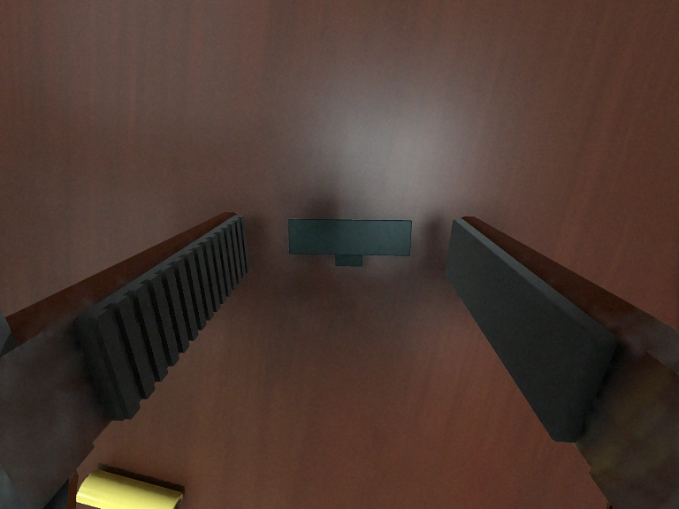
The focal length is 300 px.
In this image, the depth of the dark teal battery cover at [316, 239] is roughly 5.2 inches.
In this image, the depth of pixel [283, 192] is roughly 5.1 inches.
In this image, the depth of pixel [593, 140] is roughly 4.7 inches.
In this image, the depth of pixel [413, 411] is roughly 5.8 inches.
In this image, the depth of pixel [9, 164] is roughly 5.3 inches.
